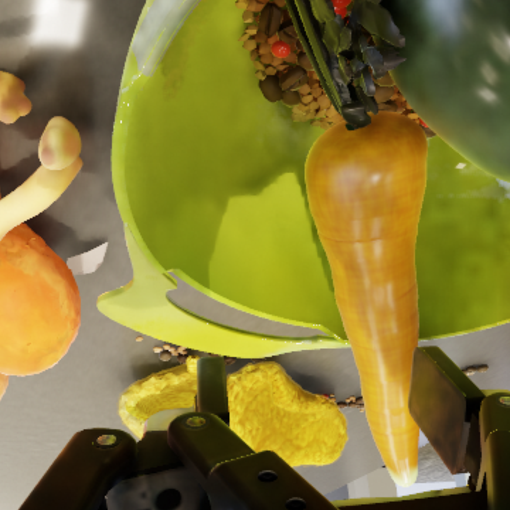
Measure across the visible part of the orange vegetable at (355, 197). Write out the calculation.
Physical span: about 3.5 cm
Endpoints: (309, 202), (424, 190)
Apparent span = sqrt((424 - 309)^2 + (202 - 190)^2) = 116 px
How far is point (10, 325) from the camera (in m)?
0.243
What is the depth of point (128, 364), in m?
0.446
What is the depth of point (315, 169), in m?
0.171
